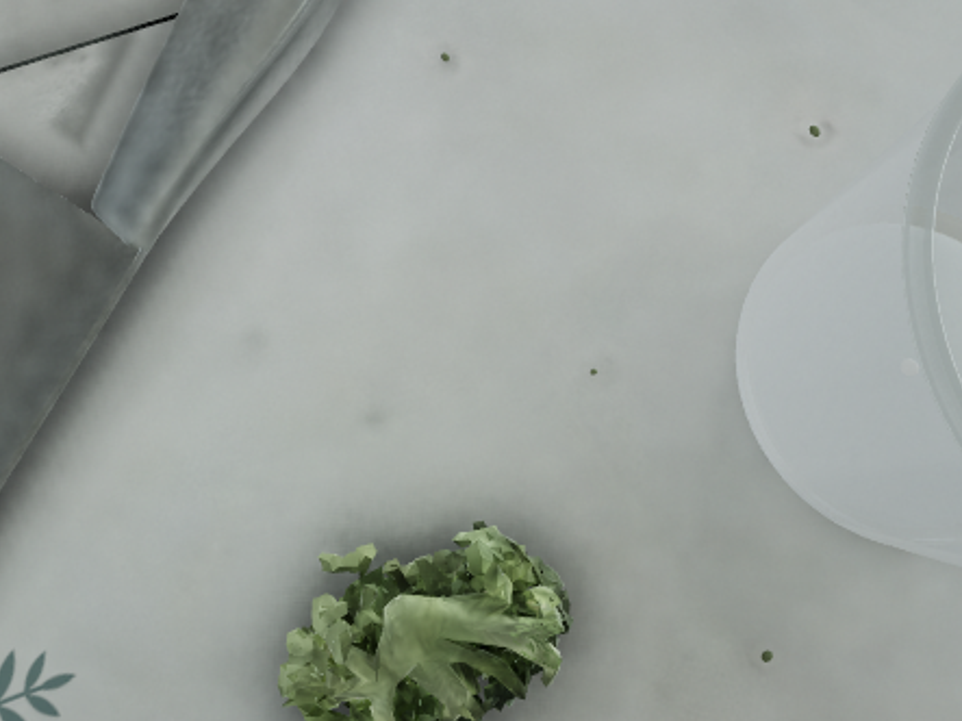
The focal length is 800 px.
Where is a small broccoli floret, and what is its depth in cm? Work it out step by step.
Pixel: (463, 613)
Opposite edges: (280, 670), (568, 612)
Size in the image = √((568 - 280)² + (670 - 612)²) = 294 px
Actual size ≈ 4.1 cm
Depth = focal length × actual size / size in the image = 800 × 4.1 / 294 = 11.2 cm
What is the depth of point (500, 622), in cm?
10.7
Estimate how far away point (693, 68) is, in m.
0.151
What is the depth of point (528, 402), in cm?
13.7
